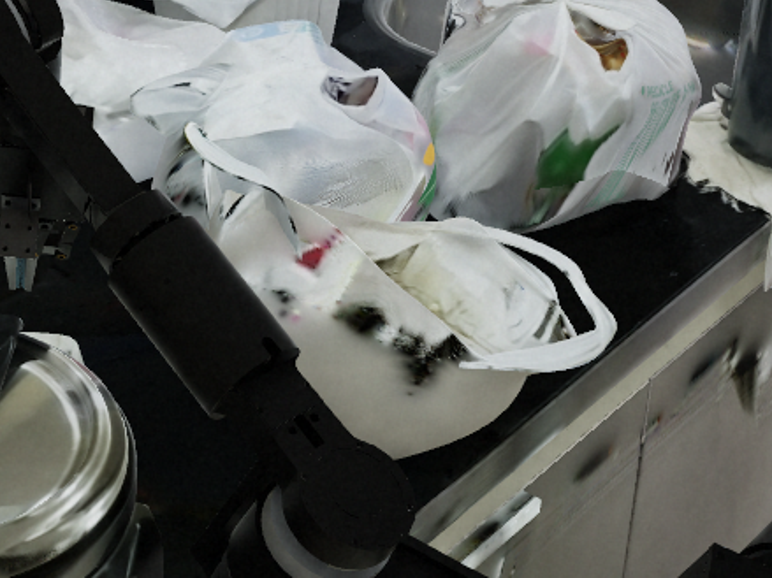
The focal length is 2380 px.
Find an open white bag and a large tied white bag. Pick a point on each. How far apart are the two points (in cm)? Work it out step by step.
Open white bag: at (459, 317), depth ≈ 170.1 cm
Large tied white bag: at (616, 106), depth ≈ 186.1 cm
Gap in the image plane ≈ 21.4 cm
Depth gap = 186.1 − 170.1 = 16.0 cm
Straight-line distance = √(gap in the image plane² + depth gap²) = √(21.4² + 16.0²) = 26.7 cm
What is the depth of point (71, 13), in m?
2.038
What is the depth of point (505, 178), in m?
1.906
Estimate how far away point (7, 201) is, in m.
1.672
